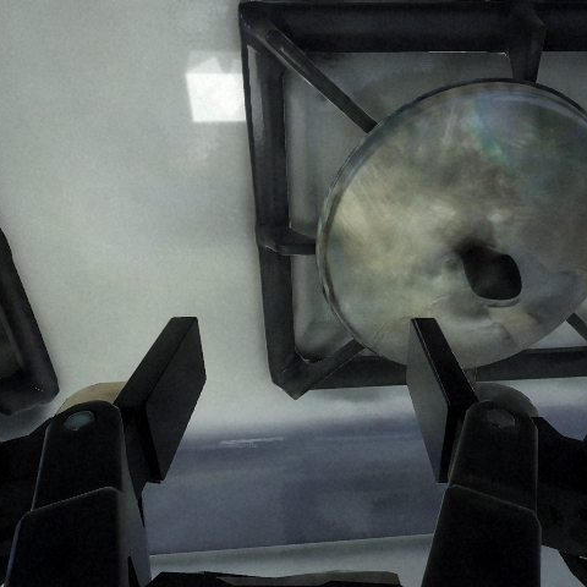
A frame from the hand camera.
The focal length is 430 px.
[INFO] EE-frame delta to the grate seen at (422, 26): 2.0 inches right, then 3.6 inches up, then 5.0 inches forward
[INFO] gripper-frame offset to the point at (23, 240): 6.5 inches left, then 0.5 inches down, then 5.0 inches forward
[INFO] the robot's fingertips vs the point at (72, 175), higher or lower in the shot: lower
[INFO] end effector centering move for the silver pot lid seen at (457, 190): 2.6 inches right, then 0.9 inches up
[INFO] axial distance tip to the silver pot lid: 3.6 inches
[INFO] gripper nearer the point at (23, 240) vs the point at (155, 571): the point at (155, 571)
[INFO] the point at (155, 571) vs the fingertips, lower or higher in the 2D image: lower
